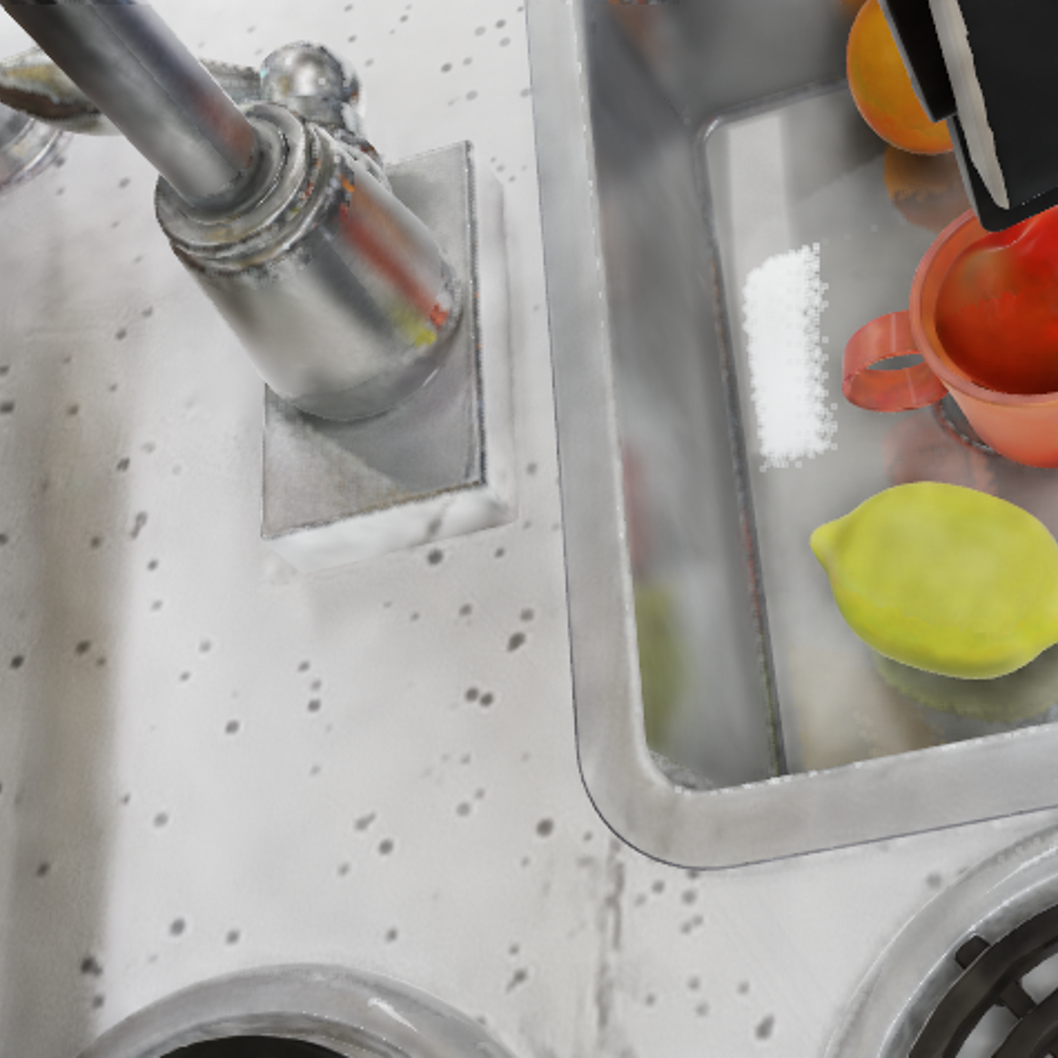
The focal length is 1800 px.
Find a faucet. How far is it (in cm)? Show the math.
Position in the image: (197, 159)
Opposite edges: (99, 108), (178, 34)
Apparent size = √((178 − 99)² + (108 − 34)²) = 108 px
Physical size ≈ 1.9 cm
Distance = focal length × physical size / apparent size = 1800 × 1.9 / 108 = 31.7 cm
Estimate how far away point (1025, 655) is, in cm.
37.9
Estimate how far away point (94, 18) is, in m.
0.292
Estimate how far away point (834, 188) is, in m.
0.471
